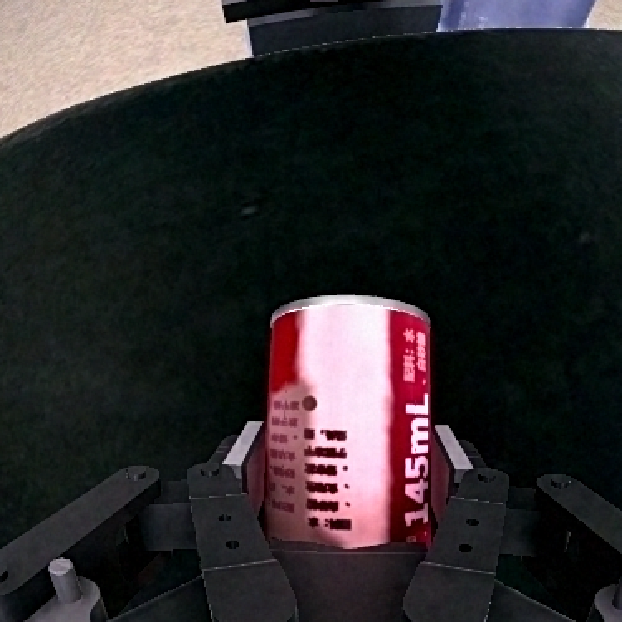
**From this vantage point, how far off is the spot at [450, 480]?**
About 112 mm.

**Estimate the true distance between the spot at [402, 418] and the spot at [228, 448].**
About 54 mm.

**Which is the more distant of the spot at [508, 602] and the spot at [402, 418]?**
The spot at [402, 418].

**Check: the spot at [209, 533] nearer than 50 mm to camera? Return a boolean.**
False

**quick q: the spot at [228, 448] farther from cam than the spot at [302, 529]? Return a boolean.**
True

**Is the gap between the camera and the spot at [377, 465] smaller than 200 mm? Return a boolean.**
True

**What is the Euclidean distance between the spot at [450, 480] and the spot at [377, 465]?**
About 20 mm.

